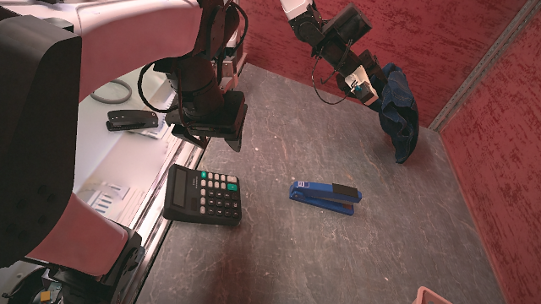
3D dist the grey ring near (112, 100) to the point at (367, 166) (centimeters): 65
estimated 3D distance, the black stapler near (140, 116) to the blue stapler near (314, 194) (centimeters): 41
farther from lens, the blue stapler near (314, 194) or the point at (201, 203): blue stapler near (314, 194)
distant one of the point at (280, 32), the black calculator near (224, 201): point at (280, 32)
